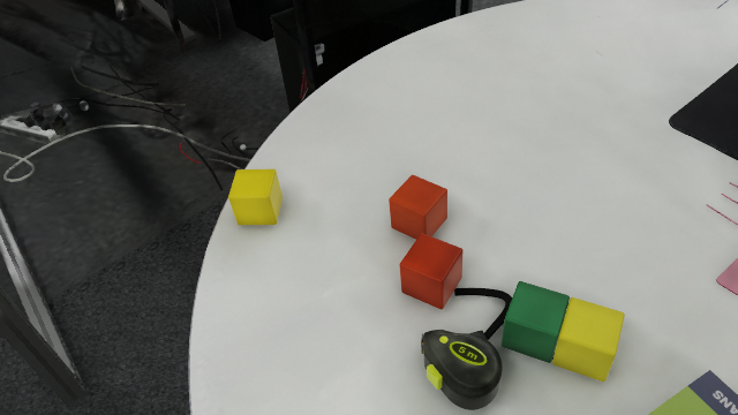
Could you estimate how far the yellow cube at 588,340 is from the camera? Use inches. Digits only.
21.5
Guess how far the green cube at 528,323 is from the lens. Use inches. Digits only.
22.2
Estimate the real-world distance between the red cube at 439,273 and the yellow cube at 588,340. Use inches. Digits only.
6.0
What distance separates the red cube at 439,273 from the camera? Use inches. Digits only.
24.0
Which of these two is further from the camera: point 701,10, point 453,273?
point 701,10
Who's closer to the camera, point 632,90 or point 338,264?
point 338,264
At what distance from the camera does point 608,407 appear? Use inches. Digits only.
21.8
